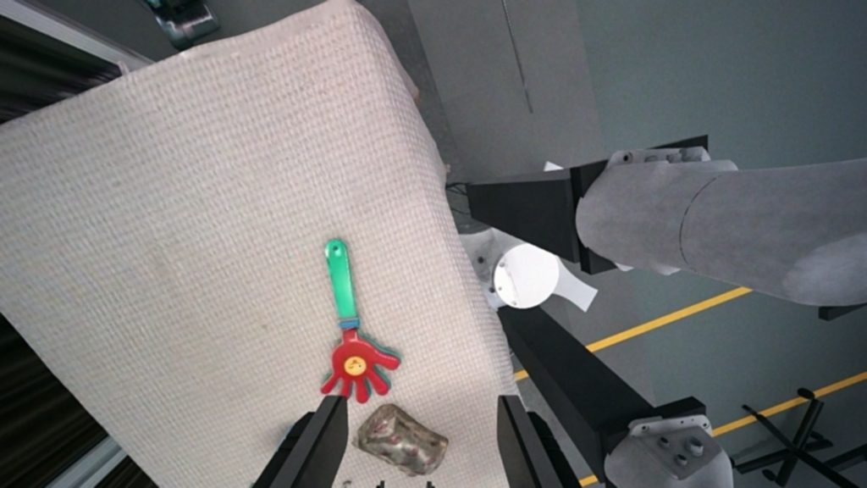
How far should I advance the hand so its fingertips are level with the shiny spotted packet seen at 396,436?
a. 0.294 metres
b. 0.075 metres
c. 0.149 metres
a

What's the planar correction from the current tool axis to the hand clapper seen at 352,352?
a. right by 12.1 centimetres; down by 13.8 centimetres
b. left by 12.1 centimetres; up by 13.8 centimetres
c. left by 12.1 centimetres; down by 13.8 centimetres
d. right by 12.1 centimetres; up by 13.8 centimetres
c

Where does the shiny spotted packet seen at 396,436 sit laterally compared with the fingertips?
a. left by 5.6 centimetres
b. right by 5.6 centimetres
a

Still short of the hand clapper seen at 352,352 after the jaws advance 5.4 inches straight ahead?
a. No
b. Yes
b

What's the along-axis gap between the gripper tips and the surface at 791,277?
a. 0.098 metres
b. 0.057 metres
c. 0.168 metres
a

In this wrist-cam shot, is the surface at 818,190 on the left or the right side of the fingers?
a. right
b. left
a

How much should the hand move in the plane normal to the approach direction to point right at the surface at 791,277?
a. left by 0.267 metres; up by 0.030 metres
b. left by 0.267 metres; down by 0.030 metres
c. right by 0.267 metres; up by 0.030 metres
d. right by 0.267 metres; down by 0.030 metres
c

